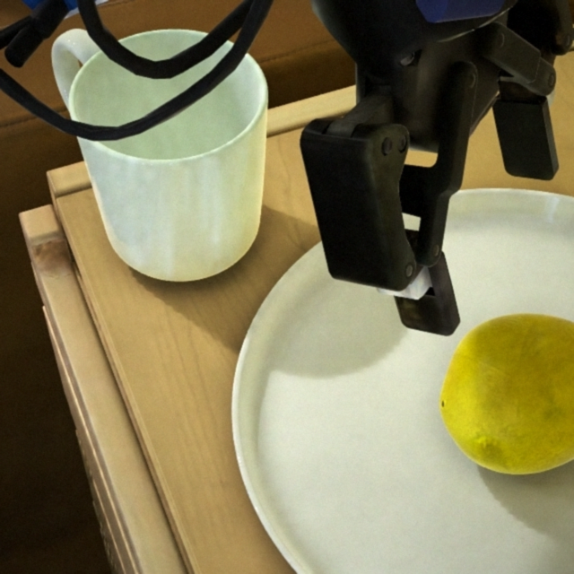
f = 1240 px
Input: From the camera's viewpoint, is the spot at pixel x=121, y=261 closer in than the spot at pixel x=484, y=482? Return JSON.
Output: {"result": false}
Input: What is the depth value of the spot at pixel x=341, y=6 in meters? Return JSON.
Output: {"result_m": 0.387}
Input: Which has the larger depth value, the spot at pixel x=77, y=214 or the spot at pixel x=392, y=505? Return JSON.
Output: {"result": "spot at pixel x=77, y=214"}
